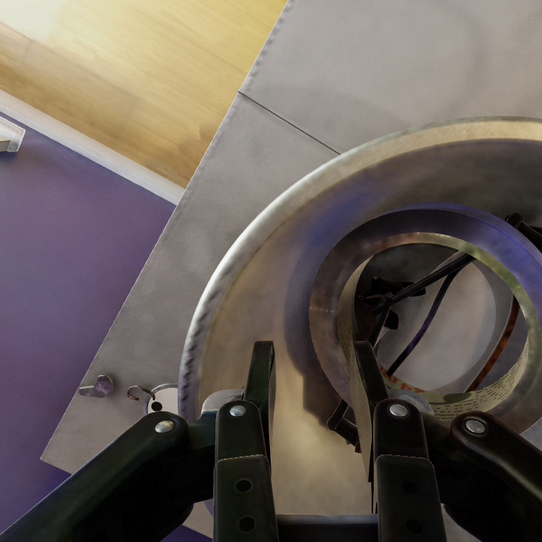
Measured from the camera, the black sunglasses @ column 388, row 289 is 21.2 centimetres away.
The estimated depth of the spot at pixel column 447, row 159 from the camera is 16.4 centimetres.
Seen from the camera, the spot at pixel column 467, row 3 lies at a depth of 18.2 centimetres.
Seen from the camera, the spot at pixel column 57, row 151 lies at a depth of 82.2 centimetres.
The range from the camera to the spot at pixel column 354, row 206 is 19.1 centimetres.
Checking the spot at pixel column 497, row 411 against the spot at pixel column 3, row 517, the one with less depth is the spot at pixel column 497, row 411.
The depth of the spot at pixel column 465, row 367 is 23.6 centimetres.
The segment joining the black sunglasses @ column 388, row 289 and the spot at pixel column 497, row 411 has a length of 6.6 centimetres.
